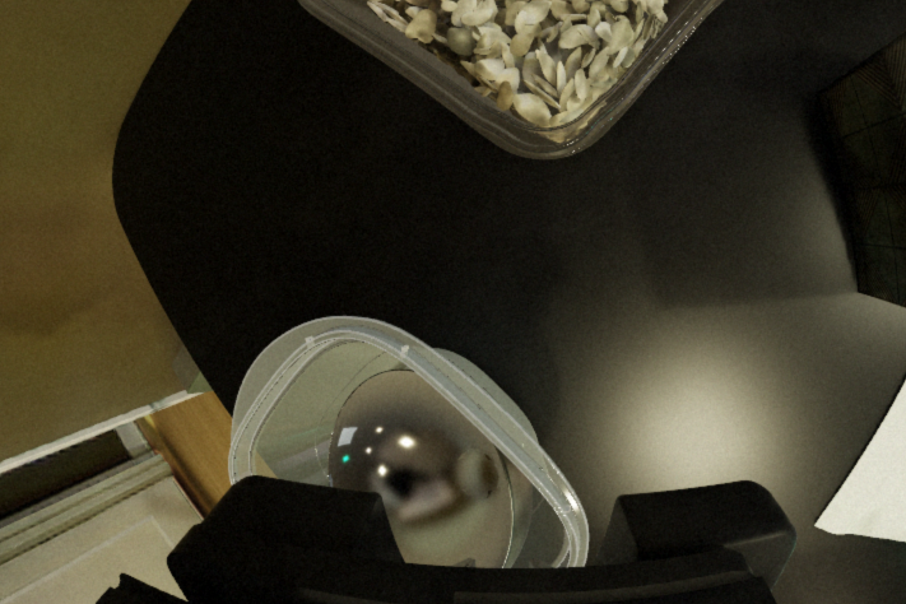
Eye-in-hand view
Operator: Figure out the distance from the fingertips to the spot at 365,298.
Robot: 172mm
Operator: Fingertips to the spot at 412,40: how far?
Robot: 253mm
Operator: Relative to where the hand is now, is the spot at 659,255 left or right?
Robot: Right
